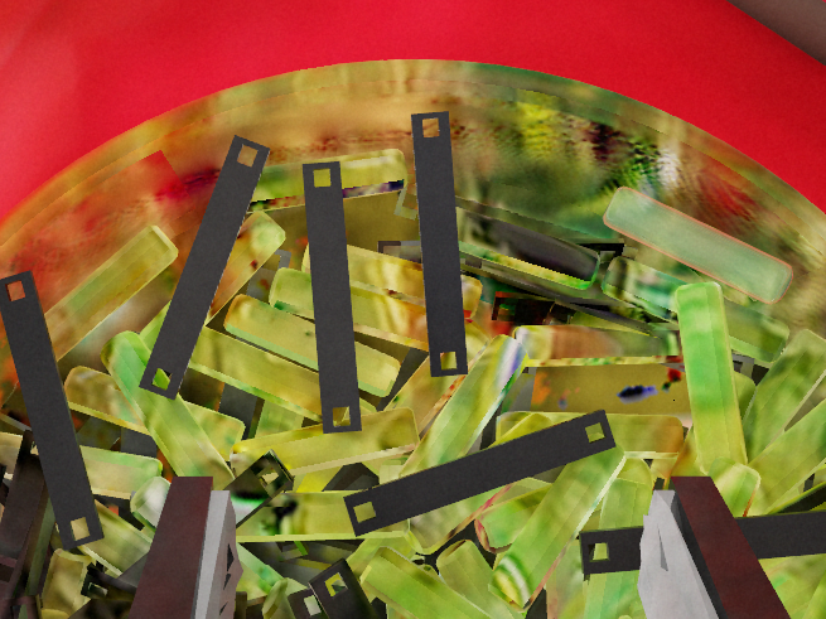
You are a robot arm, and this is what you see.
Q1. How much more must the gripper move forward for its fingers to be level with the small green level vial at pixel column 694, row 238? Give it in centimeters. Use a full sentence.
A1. The fingertips would draw level with the small green level vial at pixel column 694, row 238 after a forward move of 9.7 centimeters.

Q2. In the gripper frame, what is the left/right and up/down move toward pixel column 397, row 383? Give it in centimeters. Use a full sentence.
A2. The in-plane displacement from the gripper axis to pixel column 397, row 383 amounts to 0.1 centimeters to the right and 5.0 centimeters down.

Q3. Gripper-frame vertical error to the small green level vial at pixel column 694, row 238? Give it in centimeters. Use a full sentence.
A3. For the arm to point straight at the small green level vial at pixel column 694, row 238, its up/down shift in the gripper's own frame is 1.4 centimeters down.

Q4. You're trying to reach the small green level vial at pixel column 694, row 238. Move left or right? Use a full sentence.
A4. For alignment with the small green level vial at pixel column 694, row 238, the direction of travel is right.

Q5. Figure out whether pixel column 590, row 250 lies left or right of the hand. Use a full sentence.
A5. To center on pixel column 590, row 250, the arm must translate right.

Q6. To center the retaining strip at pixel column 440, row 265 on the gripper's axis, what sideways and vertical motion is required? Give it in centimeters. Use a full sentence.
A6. The in-plane displacement from the gripper axis to the retaining strip at pixel column 440, row 265 amounts to 0.9 centimeters to the right and 1.9 centimeters down.

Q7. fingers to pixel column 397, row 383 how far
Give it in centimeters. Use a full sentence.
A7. Pixel column 397, row 383 sits 11.0 centimeters from the gripper's fingertips.

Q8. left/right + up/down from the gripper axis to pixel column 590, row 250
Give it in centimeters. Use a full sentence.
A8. The in-plane displacement from the gripper axis to pixel column 590, row 250 amounts to 4.2 centimeters to the right and 2.3 centimeters down.

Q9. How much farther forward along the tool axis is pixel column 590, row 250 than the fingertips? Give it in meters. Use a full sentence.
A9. The approach-axis offset between the TCP and pixel column 590, row 250 is 0.109 meters.

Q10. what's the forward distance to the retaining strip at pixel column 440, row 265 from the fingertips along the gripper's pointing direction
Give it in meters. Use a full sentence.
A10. Only counting the approach direction, the retaining strip at pixel column 440, row 265 is forward of the fingertip plane by 0.096 meters.

